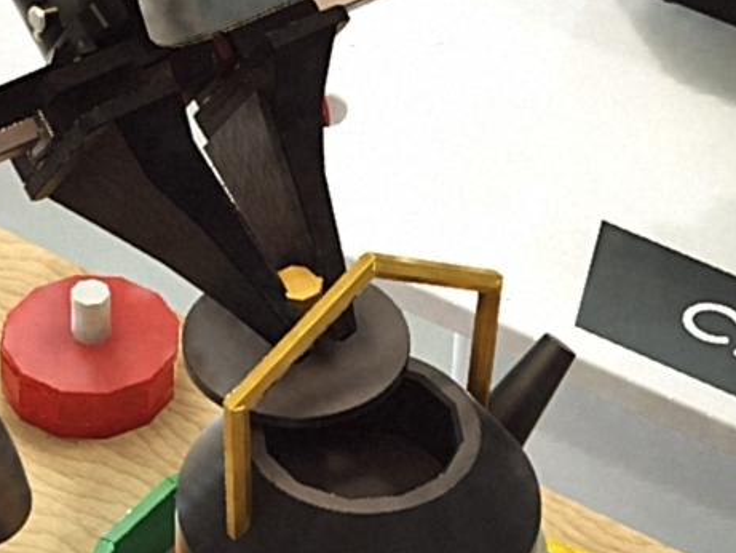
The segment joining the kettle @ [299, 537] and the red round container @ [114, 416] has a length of 0.24 m.
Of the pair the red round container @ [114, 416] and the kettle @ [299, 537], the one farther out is the red round container.
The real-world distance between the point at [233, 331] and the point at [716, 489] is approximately 0.60 m.
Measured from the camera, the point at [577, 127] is 1.38 m away.
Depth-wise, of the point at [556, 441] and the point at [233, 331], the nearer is the point at [233, 331].
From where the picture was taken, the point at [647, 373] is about 1.28 m away.
